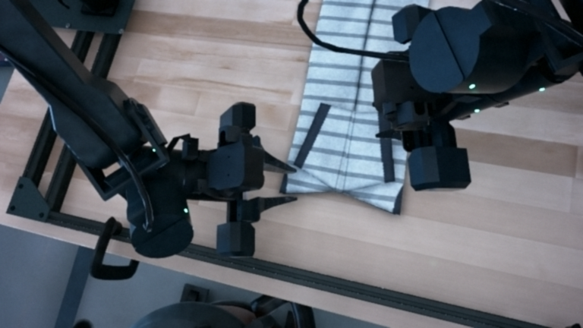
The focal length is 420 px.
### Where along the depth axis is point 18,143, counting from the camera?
roughly 702 mm

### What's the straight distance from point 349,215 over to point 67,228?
roughly 430 mm

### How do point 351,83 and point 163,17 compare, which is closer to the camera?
point 351,83

